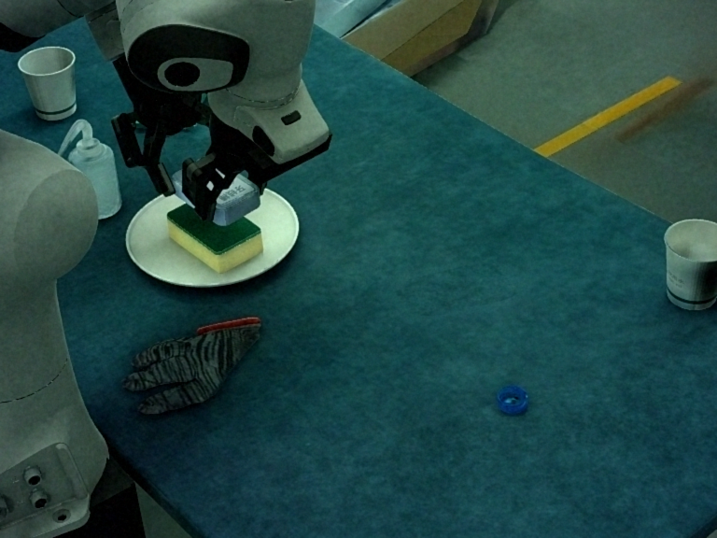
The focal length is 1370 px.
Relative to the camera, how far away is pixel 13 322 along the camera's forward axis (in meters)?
1.137

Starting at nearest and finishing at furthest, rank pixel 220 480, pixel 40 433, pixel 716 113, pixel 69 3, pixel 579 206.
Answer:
pixel 40 433, pixel 220 480, pixel 69 3, pixel 579 206, pixel 716 113

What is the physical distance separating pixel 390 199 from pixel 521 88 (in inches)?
64.29

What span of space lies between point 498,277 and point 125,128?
445 mm

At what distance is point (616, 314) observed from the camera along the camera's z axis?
148.0 cm

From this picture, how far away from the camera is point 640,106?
313.7cm

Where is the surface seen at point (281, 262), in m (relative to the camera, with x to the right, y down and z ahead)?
(-0.089, -0.007, 1.569)

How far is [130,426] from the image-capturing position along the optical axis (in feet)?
4.497

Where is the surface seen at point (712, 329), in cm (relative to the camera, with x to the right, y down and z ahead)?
(37.8, 6.4, 145.6)

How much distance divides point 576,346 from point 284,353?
30.9cm

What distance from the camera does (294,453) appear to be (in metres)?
1.334

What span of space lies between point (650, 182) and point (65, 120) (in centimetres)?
147.9

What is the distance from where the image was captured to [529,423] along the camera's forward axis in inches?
53.36

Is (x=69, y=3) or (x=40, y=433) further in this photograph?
(x=69, y=3)

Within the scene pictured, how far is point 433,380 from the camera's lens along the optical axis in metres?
1.408

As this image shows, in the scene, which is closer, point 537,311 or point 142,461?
point 142,461

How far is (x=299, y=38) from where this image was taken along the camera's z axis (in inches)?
49.95
